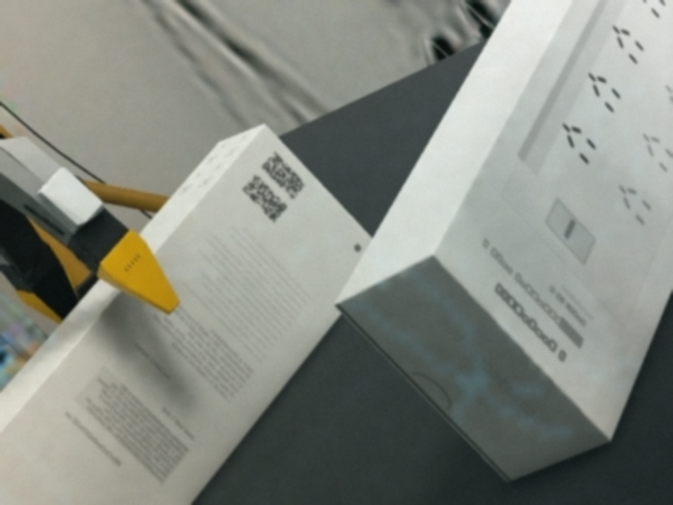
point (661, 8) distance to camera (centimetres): 98.1
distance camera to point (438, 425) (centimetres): 97.5
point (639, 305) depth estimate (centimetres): 87.9
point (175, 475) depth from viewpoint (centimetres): 113.6
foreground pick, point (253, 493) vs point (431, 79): point (253, 493)
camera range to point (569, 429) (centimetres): 83.6
